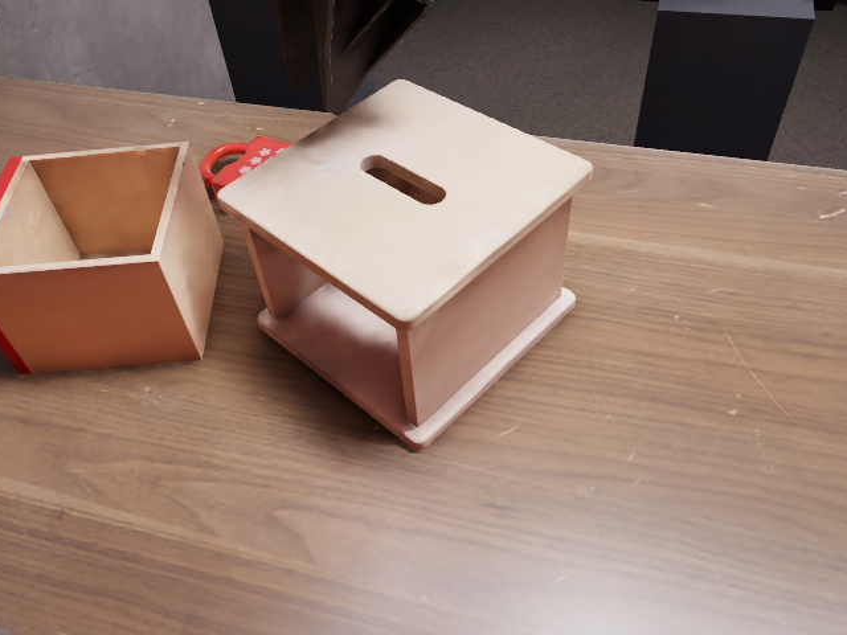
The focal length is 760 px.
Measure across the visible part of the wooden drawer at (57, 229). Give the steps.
Actual span: about 14.3 cm
Edge pixels: (52, 153), (69, 370)
Span in the image = sqrt((69 - 52)^2 + (370 - 153)^2) = 218 px
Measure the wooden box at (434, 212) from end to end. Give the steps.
Actual span: about 19.3 cm
Edge pixels: (289, 350), (521, 131)
Span in the image = sqrt((521 - 289)^2 + (350 - 131)^2) = 319 px
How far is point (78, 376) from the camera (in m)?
0.49
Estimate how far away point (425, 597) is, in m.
0.37
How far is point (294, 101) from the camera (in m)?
0.95
